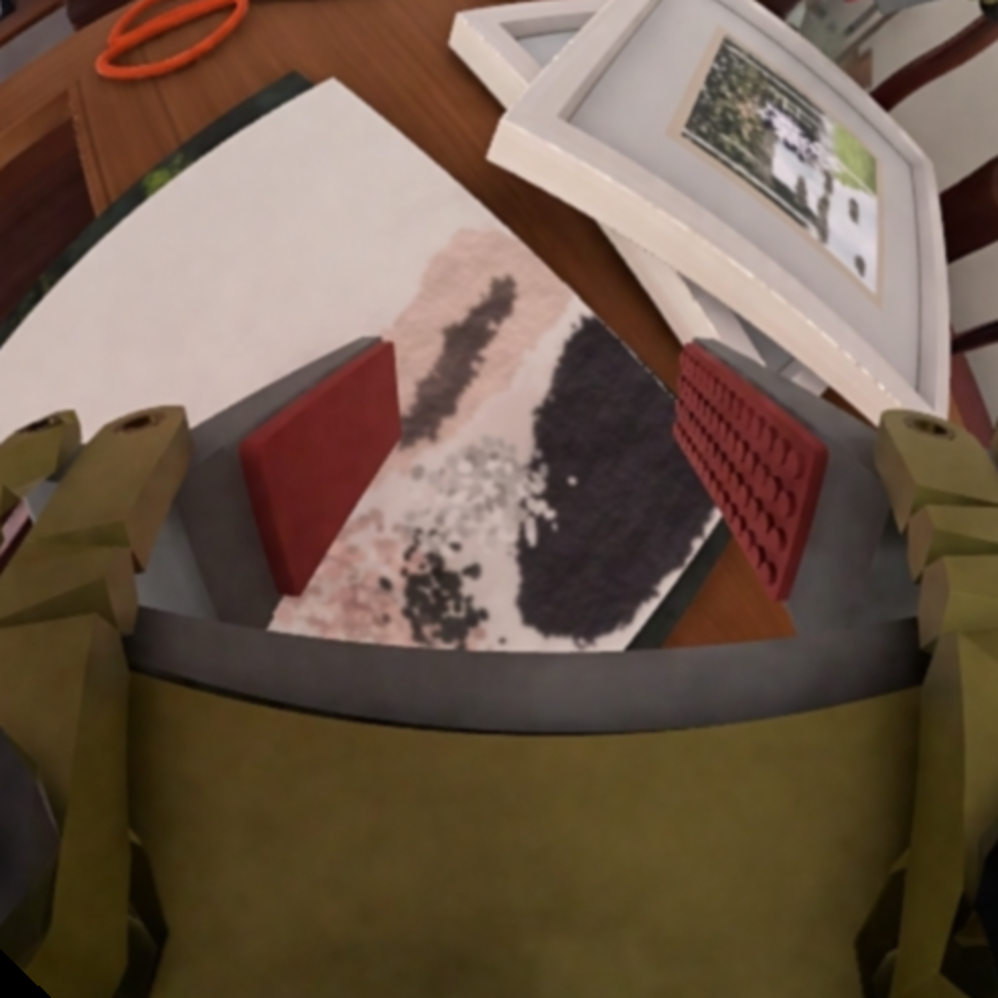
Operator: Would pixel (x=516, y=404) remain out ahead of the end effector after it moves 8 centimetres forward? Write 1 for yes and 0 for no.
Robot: 0
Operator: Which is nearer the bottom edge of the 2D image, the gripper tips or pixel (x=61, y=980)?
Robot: Pixel (x=61, y=980).
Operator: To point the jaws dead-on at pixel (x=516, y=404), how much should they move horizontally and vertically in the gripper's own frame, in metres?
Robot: 0.008 metres left, 0.026 metres down.
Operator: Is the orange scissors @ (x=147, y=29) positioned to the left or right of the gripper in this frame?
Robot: Left.
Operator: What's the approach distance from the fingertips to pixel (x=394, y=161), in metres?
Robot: Roughly 0.103 metres.
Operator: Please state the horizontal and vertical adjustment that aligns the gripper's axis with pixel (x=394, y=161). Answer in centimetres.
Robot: 5.8 centimetres left, 6.6 centimetres up.
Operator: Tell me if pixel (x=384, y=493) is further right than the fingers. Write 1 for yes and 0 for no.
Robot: 0
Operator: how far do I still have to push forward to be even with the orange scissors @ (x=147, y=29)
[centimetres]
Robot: Roughly 13.0 centimetres.
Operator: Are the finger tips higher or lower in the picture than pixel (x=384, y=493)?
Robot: Higher.
